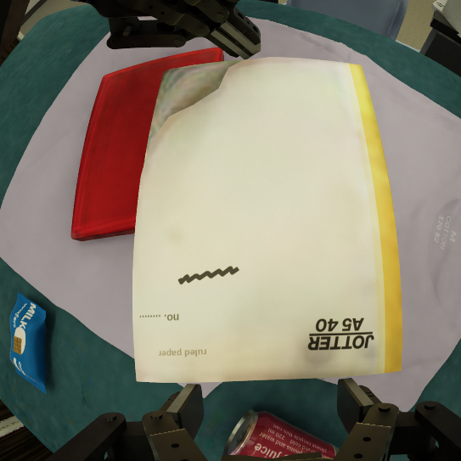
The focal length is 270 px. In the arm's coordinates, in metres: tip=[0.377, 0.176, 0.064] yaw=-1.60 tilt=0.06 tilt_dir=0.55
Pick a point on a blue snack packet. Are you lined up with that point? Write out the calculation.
Blue snack packet: at (32, 365)
Spot straight below the gripper: (272, 358)
Offset right in the picture ≈ -0.264 m
Offset up in the picture ≈ -0.020 m
Picture right, in the arm's axes = (cos(yaw), sin(yaw)) = (cos(-1.60), sin(-1.60)) = (-0.029, -1.000)
Picture up, in the arm's axes = (-sin(yaw), cos(yaw)) = (1.000, -0.029)
Move = offset right * picture right + offset up * picture up = -0.264 * (-0.029, -1.000) + (-0.020) * (1.000, -0.029) = (-0.012, 0.265) m
New position = tip + move = (0.377, 0.176) + (-0.012, 0.265) = (0.365, 0.441) m
Length of the move = sqrt((-0.012)^2 + 0.265^2) = 0.265 m
Lined up (within 0.02 m)? 0.265 >= 0.02, so no
